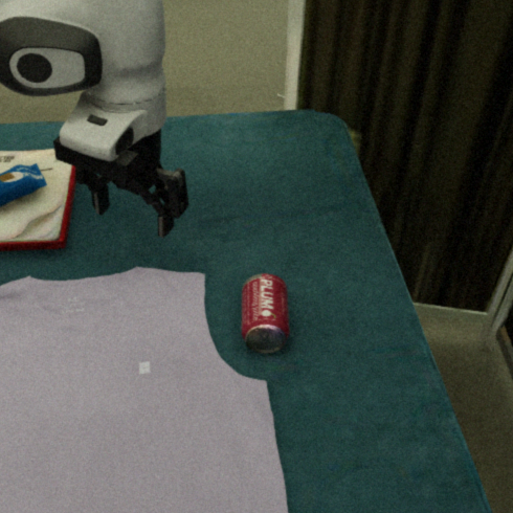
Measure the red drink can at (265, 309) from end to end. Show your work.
Physical span ≈ 10.2 cm
Edge pixels: (265, 273), (265, 353)
Apparent span = 353 - 273 = 80 px
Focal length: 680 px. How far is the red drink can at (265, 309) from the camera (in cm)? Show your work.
Distance from the camera = focal length · physical span / apparent span = 680 · 10.2 / 80 = 86.7 cm
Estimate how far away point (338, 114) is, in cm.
138.2
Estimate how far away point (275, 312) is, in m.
0.839
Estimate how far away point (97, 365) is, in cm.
83.5
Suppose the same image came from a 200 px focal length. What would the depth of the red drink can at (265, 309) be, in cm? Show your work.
Distance from the camera = focal length · physical span / apparent span = 200 · 10.2 / 80 = 25.5 cm
